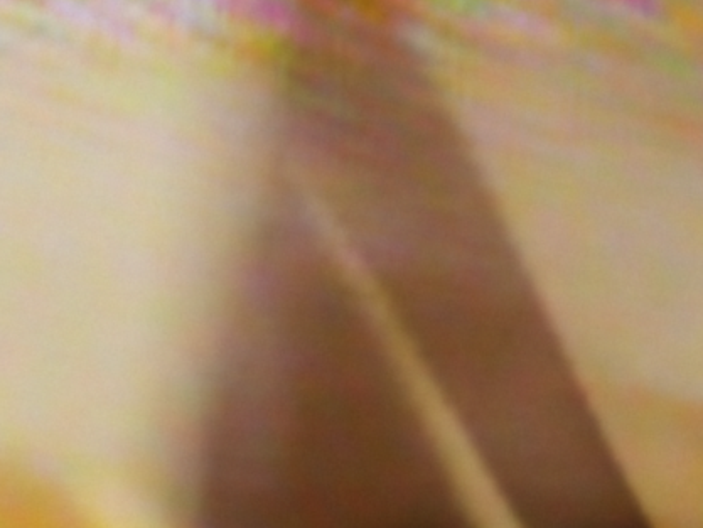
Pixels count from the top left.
[request] how far apart point x=503, y=292 and point x=230, y=27
In cm, please. Just the number.
[reply] 3.3
[request] what's the real distance point x=410, y=147 to point x=142, y=260
In cm, please. Just the number.
[reply] 2.5
[request] What depth does the camera see point x=230, y=27 at in cm? Just the number.
[reply] 15.4
[request] I'd like the distance from the camera to point x=584, y=218. In cm, please. Just the number.
[reply] 15.1
[request] Measure the straight-line distance from point x=673, y=145 to point x=423, y=520. In cm, please. Just the number.
[reply] 4.0
